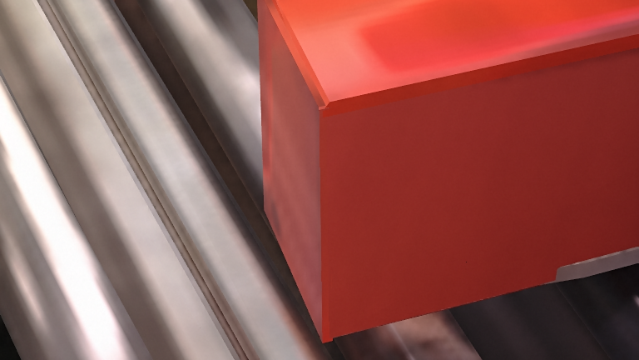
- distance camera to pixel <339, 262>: 23in
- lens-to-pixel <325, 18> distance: 23in
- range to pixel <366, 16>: 23in
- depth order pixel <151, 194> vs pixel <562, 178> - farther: Pixel <151, 194>
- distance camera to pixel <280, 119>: 24in
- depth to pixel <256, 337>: 25in
